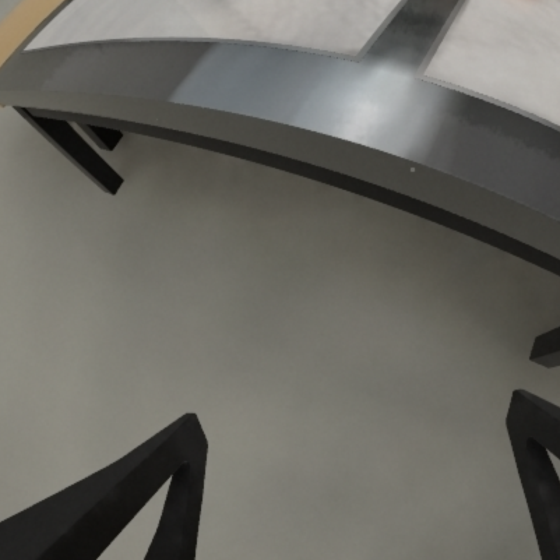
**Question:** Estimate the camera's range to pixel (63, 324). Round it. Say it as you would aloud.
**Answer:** sixty-seven centimetres

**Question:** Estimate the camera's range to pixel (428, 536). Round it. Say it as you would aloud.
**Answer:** forty-two centimetres

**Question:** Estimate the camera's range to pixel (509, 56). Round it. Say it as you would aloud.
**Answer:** twenty-one centimetres

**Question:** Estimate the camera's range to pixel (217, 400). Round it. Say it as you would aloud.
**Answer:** fifty-five centimetres

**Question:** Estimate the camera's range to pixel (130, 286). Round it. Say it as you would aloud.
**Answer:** sixty-six centimetres

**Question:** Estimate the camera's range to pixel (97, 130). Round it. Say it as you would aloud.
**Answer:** seventy-three centimetres

